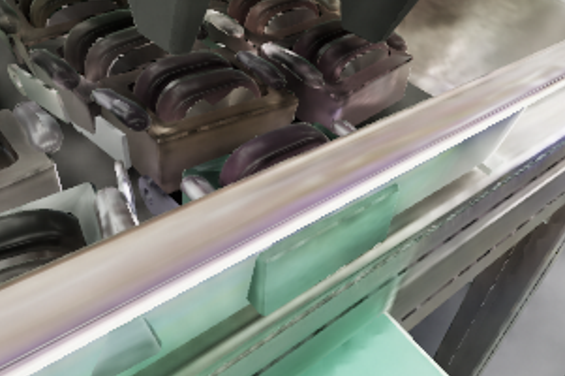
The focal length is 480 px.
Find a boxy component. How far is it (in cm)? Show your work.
Location: (321, 252)
Edge pixels: (248, 294), (397, 196)
Span in the image = sqrt((397 - 248)^2 + (294 - 196)^2) = 178 px
True span ≈ 4.4 cm
Depth = focal length * true span / span in the image = 480 * 4.4 / 178 = 11.9 cm
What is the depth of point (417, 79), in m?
0.218
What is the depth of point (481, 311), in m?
0.417
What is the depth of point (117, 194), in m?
0.097
